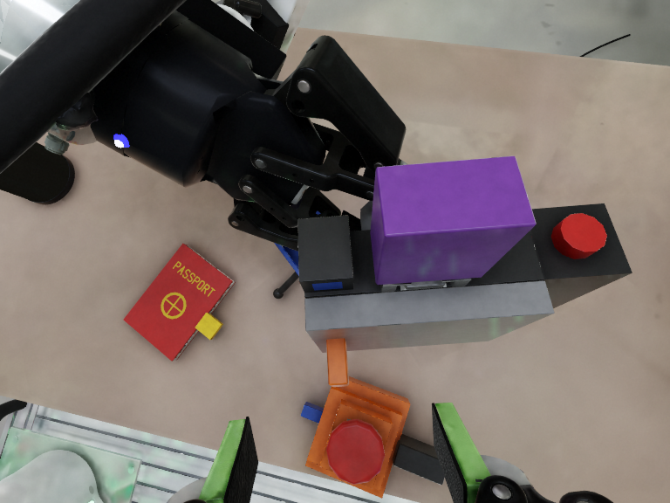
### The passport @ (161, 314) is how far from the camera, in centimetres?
46.1

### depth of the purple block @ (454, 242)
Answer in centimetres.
11.4

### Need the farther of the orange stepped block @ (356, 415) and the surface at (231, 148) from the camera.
orange stepped block @ (356, 415)

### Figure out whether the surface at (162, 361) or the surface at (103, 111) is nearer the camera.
surface at (103, 111)

